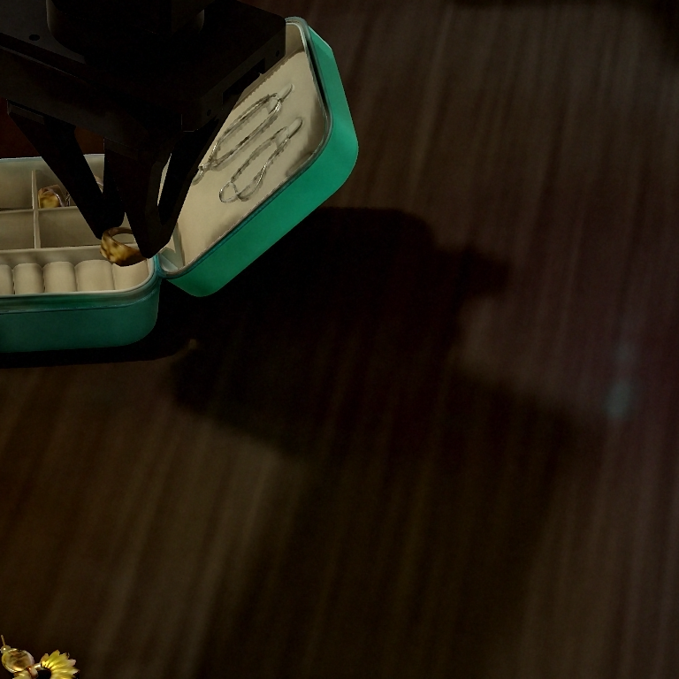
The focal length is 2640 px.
Compute the depth of the fine silver necklace @ (278, 149) in camera coordinates. Answer: 1063 mm
Depth of the gold ring @ (109, 249) from the viewer? Answer: 1016 mm
Please report the distance between the lens and point (84, 248). Answer: 1068 mm
Estimate how far from the lens point (43, 111) is. Answer: 959 mm
Give the depth of point (29, 109) relative to the camera. Answer: 964 mm
Between point (299, 67) and point (171, 72), which is further from where the shot was taken? Answer: point (299, 67)
